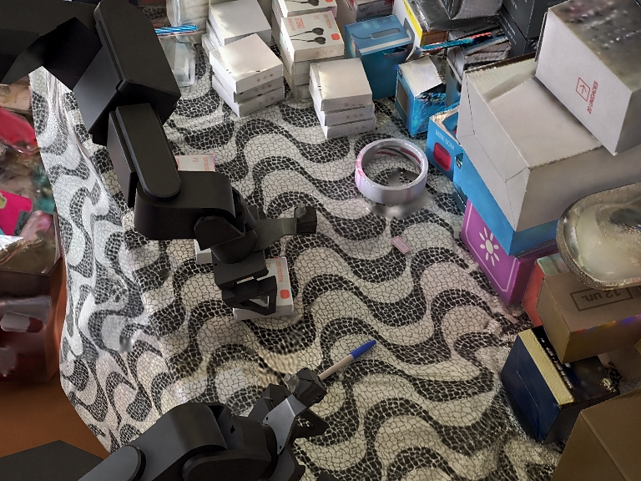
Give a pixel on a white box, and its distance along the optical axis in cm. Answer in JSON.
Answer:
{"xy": [613, 94], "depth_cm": 134.4}

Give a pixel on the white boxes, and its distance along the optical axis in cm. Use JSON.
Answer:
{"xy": [345, 81], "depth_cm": 176.8}

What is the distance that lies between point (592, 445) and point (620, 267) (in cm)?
20.1

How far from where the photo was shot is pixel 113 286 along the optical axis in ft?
6.958

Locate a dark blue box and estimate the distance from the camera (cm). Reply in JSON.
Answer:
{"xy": [547, 383], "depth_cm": 143.1}

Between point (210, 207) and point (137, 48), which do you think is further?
point (137, 48)

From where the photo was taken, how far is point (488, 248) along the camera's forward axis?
5.325 ft

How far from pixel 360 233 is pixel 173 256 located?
0.251m

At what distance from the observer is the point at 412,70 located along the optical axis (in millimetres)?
1773

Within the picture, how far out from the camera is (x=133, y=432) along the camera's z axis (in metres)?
2.172

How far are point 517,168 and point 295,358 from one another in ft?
1.213

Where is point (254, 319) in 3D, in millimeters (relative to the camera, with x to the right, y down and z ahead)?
(-83, 99, 1598)

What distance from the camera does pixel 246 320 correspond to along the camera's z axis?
159.7 centimetres

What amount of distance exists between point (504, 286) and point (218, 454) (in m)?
0.563

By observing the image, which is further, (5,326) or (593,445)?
(5,326)

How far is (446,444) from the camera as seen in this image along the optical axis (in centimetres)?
147.3

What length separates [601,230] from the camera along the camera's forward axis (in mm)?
1414

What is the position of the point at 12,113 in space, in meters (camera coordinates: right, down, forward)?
(-0.642, -0.266, 2.659)

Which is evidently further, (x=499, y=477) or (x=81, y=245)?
(x=81, y=245)

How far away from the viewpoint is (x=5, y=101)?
8.943 ft
